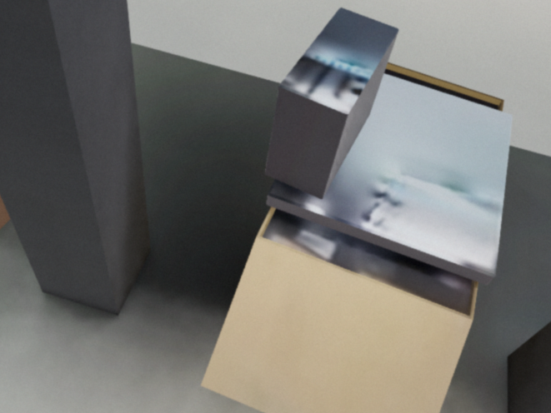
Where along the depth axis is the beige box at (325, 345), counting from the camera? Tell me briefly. Estimated at 713 mm.
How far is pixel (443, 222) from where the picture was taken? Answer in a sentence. I'd estimate 750 mm.
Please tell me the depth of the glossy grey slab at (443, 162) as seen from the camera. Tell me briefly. Around 823 mm.
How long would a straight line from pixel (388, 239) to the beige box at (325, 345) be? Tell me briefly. Roughly 162 mm in a straight line.
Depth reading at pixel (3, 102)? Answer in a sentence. That's 574 mm.
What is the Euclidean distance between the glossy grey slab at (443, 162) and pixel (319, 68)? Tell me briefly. Best guess: 276 mm.
